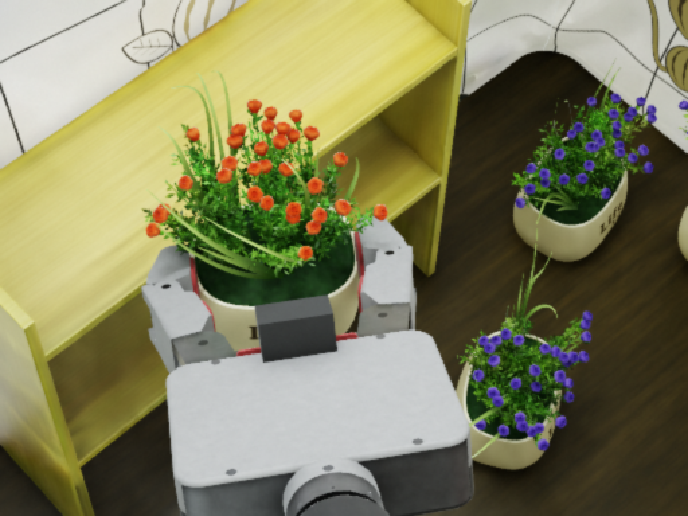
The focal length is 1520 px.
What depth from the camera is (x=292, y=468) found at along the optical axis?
0.718 meters

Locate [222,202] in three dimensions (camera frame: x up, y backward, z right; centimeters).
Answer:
(3.4, -91.5, -7.3)

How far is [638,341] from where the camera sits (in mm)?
1420

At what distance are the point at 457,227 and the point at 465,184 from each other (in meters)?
0.051

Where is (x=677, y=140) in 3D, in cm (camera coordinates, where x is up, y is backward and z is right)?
(11.8, -152.5, 33.5)

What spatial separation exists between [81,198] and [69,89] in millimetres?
81

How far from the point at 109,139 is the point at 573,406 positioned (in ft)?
1.706

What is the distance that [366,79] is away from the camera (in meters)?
1.141

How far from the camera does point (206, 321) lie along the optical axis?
33.79 inches

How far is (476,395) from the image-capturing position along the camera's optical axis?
1.319 m

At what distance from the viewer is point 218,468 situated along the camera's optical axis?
28.41 inches

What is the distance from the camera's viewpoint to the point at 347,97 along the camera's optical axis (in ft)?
3.715

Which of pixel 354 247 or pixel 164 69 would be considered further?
pixel 164 69

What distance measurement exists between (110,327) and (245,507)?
1.717 feet

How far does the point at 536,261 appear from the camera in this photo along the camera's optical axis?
1461mm

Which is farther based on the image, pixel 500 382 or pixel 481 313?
pixel 481 313

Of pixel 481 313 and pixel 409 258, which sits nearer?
pixel 409 258
